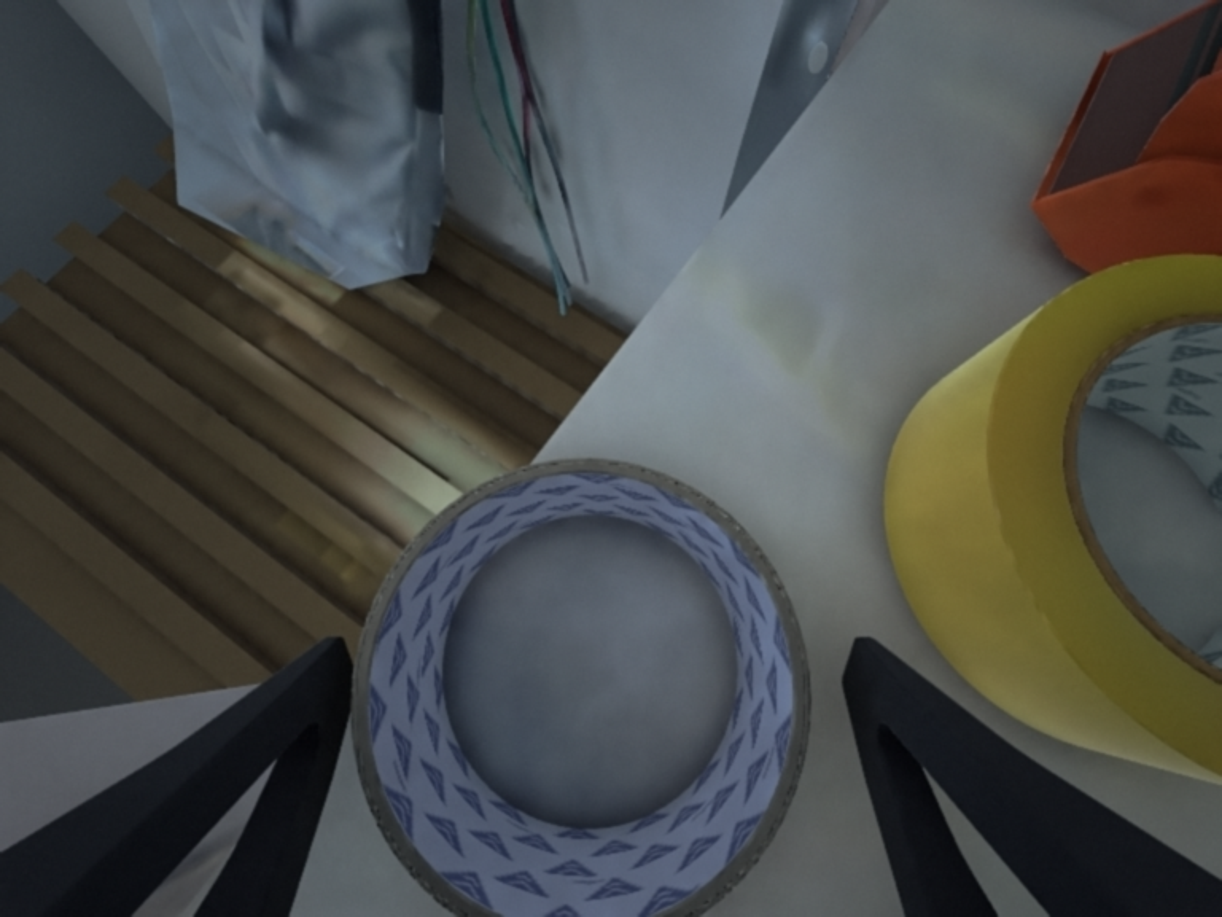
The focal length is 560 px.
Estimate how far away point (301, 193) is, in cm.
66.2
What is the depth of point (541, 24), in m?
0.398
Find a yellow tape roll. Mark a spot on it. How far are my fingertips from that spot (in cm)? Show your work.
Where the fingertips would meet: at (599, 658), depth ≈ 11.1 cm
Yellow tape roll: at (1000, 473), depth ≈ 11.1 cm
Forward = object depth - fingertip depth = 11.1 - 11.1 = 0.0 cm
Right of the fingertips ≈ 8.0 cm
Down from the fingertips ≈ -3.7 cm
Total distance = √(forward² + right² + down²) = √(0.0² + 8.0² + (-3.7)²) = 8.8 cm
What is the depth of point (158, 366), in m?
0.684
